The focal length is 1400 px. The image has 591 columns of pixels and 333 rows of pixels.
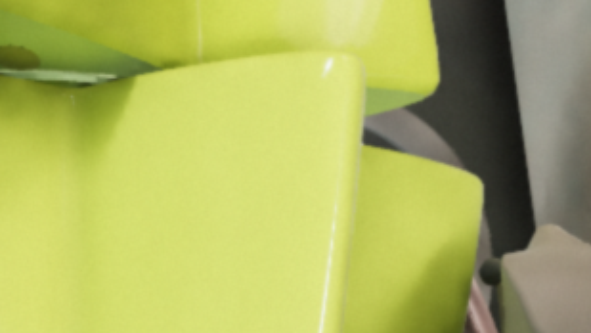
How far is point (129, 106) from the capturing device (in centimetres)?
7.8

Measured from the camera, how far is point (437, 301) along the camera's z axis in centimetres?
9.6

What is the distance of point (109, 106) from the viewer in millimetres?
79

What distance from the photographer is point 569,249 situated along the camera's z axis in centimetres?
9.5

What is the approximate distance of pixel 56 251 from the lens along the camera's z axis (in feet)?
0.260

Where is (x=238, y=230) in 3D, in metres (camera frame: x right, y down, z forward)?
(-0.003, 0.003, 0.073)

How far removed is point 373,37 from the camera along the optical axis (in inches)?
3.34

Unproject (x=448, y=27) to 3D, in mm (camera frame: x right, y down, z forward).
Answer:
(32, -29, 294)

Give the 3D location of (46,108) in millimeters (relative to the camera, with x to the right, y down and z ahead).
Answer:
(-14, -3, 80)

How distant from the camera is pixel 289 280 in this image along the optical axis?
0.072 meters

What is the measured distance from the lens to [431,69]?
8.6 centimetres

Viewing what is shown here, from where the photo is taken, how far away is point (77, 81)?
81 mm
